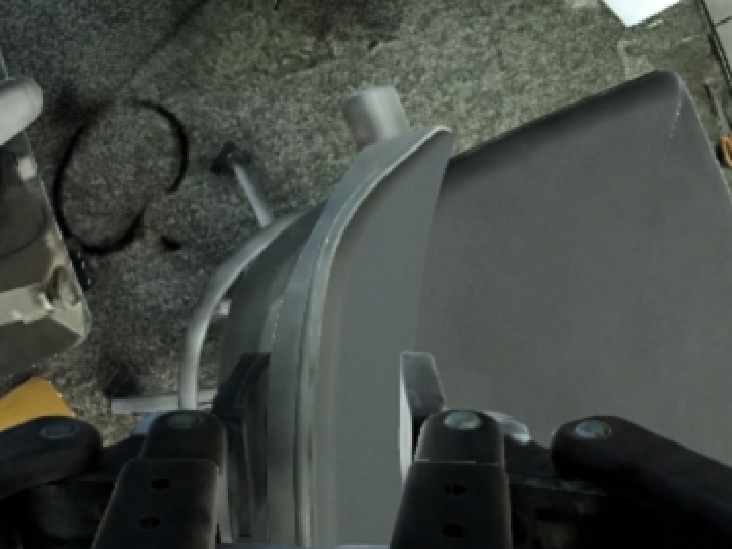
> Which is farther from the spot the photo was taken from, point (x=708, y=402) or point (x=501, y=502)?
point (x=708, y=402)
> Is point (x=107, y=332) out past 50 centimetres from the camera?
yes
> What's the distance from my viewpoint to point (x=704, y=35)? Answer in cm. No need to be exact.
163 centimetres
